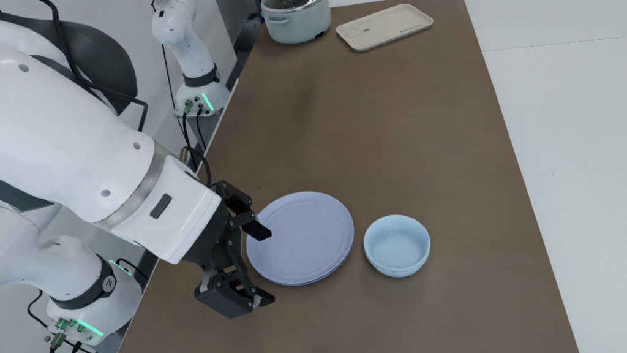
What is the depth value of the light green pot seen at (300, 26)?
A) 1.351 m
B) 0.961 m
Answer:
A) 1.351 m
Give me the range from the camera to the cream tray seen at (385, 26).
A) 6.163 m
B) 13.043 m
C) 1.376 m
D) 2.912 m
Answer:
C) 1.376 m
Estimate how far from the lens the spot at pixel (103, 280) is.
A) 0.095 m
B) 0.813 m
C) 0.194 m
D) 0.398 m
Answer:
B) 0.813 m
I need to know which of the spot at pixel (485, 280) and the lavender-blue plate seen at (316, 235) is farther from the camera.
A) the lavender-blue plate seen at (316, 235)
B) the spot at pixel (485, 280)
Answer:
A) the lavender-blue plate seen at (316, 235)
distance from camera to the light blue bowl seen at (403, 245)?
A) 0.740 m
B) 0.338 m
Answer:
A) 0.740 m
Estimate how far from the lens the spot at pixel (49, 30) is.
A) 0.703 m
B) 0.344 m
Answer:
B) 0.344 m
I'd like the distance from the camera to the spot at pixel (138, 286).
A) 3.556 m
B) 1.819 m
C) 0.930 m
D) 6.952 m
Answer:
C) 0.930 m
